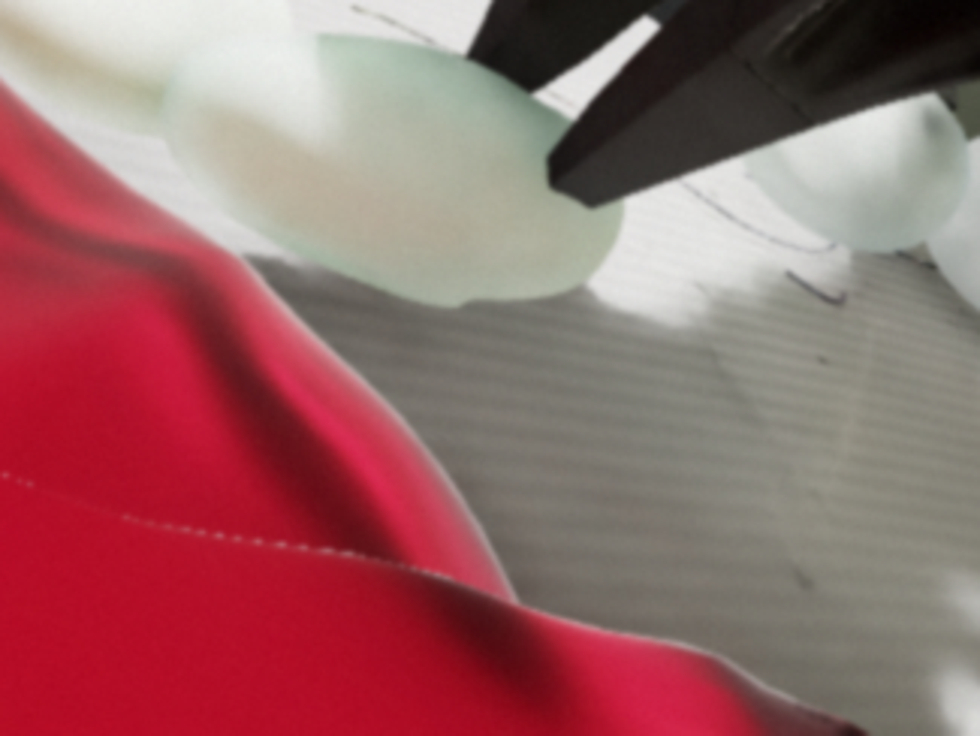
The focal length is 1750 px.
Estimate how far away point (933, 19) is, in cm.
23.8
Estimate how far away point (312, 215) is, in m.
0.247
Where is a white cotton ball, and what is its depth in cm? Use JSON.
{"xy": [405, 206], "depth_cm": 24.0}
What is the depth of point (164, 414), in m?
0.165
